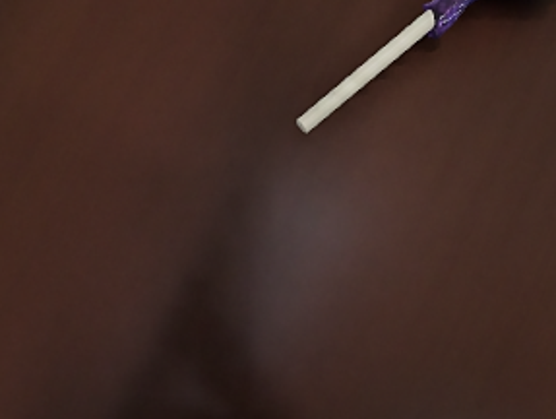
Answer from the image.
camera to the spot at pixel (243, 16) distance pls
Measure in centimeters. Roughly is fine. 11 cm.
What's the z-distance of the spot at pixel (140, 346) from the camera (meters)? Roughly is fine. 0.09 m.
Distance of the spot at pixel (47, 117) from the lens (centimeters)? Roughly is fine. 10 cm.
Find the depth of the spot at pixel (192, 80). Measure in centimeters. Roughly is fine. 10 cm.
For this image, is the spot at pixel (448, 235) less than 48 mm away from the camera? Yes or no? No.
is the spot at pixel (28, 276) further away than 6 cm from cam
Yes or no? Yes.
